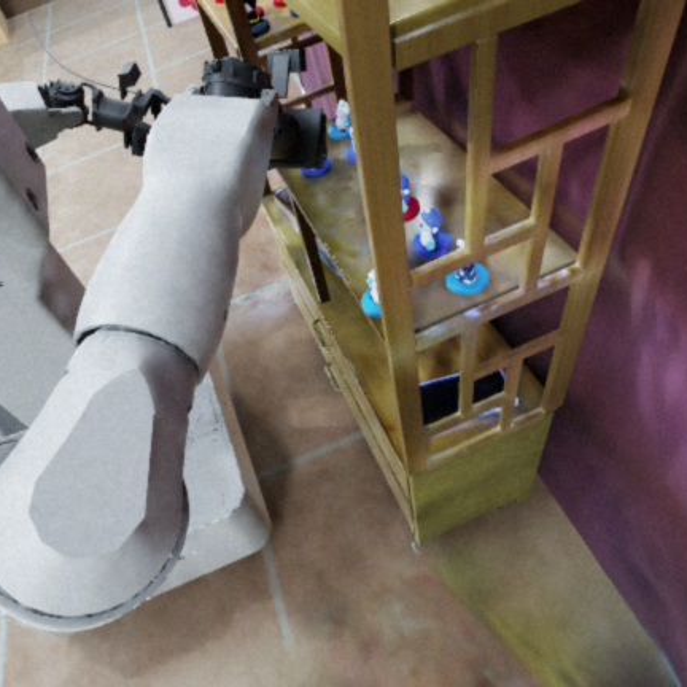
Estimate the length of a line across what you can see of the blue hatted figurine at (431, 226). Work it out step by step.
Real span ≈ 5.5 cm
Endpoints: (431, 208), (431, 257)
Apparent span = 257 − 208 = 49 px
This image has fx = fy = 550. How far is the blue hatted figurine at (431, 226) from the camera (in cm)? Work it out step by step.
Distance = focal length × real span / apparent span = 550 × 5.5 / 49 = 61.7 cm
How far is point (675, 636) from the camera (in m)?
0.803
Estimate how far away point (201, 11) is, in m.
0.974
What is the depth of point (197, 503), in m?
0.990
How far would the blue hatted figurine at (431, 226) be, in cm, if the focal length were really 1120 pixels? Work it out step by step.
Distance = focal length × real span / apparent span = 1120 × 5.5 / 49 = 125.7 cm
